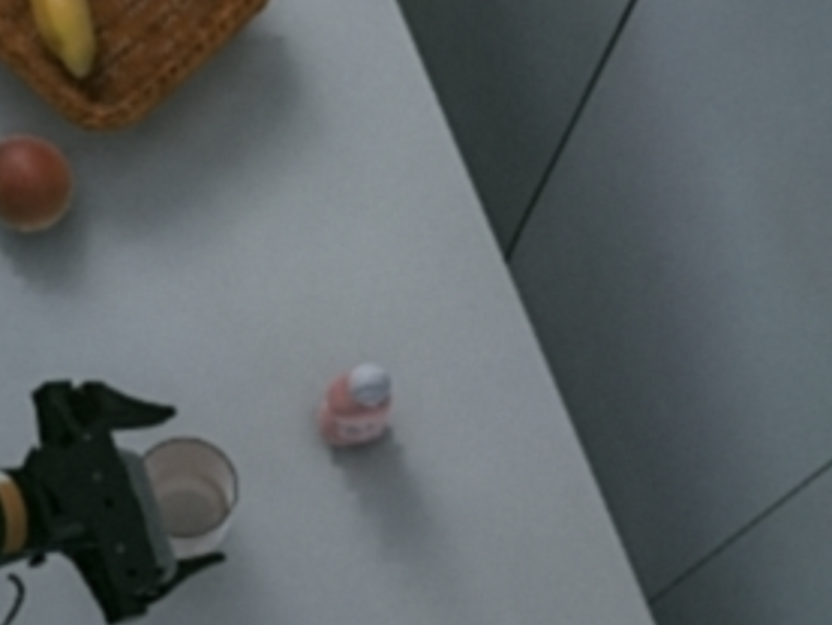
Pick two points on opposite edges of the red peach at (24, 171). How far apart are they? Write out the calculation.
Actual size ≈ 6.7 cm
Edge pixels: (24, 135), (24, 230)
Size in the image = 230 - 135 = 95 px
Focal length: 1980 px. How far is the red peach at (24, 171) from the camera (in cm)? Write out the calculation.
Depth = focal length × actual size / size in the image = 1980 × 6.7 / 95 = 139.6 cm
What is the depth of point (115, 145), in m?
1.467
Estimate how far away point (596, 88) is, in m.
1.641
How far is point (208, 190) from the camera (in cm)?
147.6
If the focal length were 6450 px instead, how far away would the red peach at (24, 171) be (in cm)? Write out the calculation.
Depth = focal length × actual size / size in the image = 6450 × 6.7 / 95 = 454.9 cm
